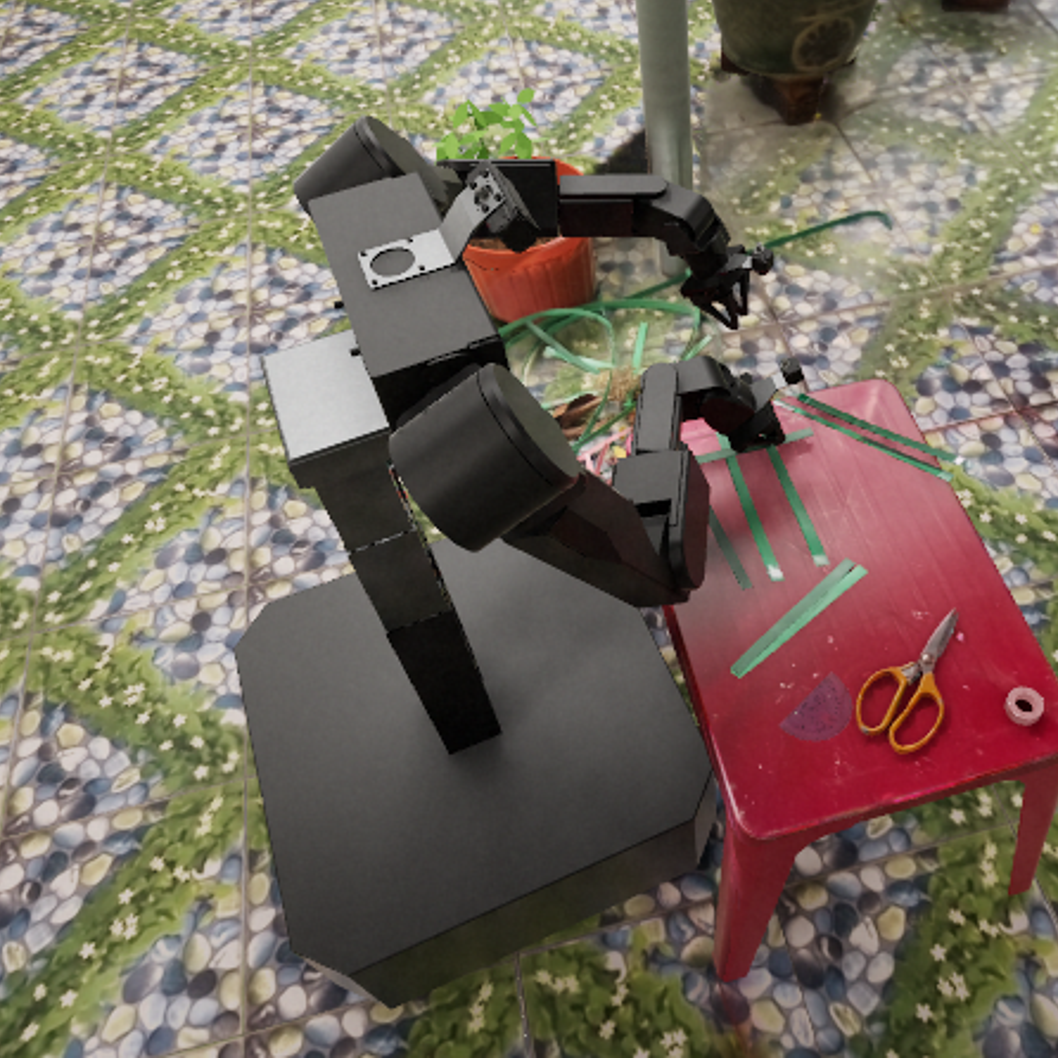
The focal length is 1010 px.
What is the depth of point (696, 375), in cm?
129.6
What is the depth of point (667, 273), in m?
2.436
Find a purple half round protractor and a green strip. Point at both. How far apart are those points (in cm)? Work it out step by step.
Purple half round protractor: at (831, 696), depth ≈ 122.0 cm
Green strip: at (805, 601), depth ≈ 130.1 cm
Gap across the image ≈ 10.7 cm
Depth gap = 130.1 − 122.0 = 8.1 cm
Total distance = √(gap across the image² + depth gap²) = √(10.7² + 8.1²) = 13.4 cm
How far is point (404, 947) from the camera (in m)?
1.296
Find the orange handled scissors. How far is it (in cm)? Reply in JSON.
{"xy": [928, 689], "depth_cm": 121.0}
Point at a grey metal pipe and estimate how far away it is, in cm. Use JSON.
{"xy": [670, 22], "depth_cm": 194.1}
